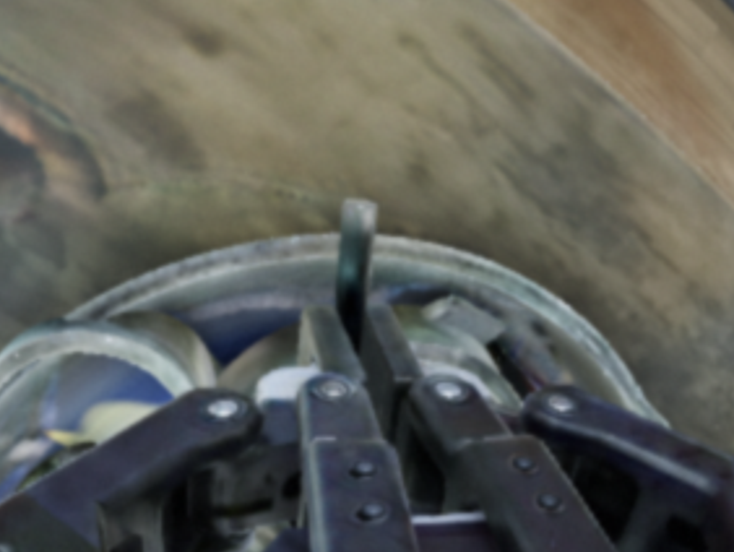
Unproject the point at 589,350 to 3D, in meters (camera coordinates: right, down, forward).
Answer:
(0.070, 0.023, 0.242)

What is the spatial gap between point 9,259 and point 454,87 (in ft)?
0.506

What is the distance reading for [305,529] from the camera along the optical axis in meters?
0.097

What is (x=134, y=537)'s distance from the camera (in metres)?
0.101

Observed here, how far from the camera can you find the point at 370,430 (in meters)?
0.115

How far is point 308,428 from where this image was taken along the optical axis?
11.5 centimetres

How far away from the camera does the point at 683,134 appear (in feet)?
3.592

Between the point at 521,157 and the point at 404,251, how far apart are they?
63 millimetres

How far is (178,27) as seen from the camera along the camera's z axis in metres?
0.224

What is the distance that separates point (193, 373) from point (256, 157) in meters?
0.070

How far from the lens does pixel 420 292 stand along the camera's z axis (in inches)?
9.65

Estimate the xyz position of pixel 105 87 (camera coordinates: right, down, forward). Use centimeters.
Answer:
(-7.8, -5.8, 22.5)

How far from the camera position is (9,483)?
244mm

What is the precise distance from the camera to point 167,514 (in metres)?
0.119

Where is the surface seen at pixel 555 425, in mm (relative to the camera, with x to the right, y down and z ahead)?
(31, 24, 125)
